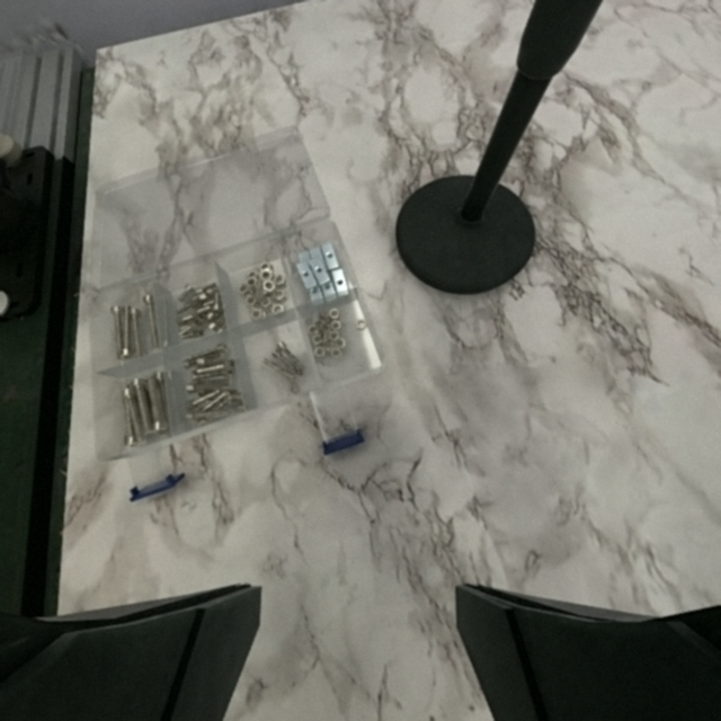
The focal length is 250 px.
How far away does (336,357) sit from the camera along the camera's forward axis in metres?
0.184

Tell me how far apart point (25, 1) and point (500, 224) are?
0.588 meters

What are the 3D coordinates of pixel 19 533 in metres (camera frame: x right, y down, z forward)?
(-0.242, 0.123, 0.178)

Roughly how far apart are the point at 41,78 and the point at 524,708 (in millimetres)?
648

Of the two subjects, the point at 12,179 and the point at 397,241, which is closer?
the point at 397,241

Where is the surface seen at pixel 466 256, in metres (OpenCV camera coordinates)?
(0.080, -0.078, 0.188)

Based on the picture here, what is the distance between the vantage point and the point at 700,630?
0.082 ft

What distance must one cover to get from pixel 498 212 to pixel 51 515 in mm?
417

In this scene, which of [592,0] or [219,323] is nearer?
[592,0]

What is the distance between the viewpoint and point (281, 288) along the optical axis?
0.205 m

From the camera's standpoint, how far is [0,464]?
191 mm

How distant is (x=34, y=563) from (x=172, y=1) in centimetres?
59.1

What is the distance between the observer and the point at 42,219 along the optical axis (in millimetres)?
245

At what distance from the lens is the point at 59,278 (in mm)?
238

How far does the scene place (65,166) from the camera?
0.892 ft

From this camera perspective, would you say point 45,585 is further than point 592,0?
Yes

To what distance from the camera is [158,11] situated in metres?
0.307
